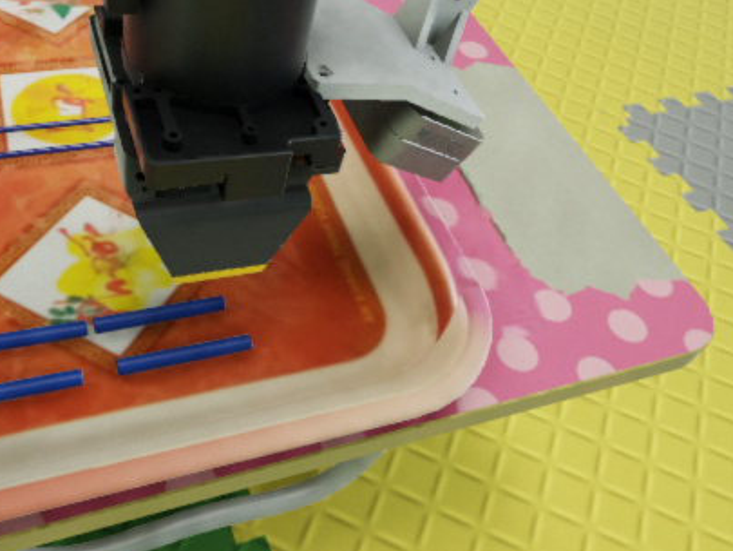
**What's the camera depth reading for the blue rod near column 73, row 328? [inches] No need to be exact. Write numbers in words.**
eleven inches

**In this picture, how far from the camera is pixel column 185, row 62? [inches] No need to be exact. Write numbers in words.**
eight inches

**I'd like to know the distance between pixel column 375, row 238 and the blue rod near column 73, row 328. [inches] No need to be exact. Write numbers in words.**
six inches

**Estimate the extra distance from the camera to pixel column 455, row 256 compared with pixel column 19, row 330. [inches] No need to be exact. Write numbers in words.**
two inches

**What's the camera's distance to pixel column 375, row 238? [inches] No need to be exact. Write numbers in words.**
fourteen inches

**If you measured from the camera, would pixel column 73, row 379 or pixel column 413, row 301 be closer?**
pixel column 73, row 379

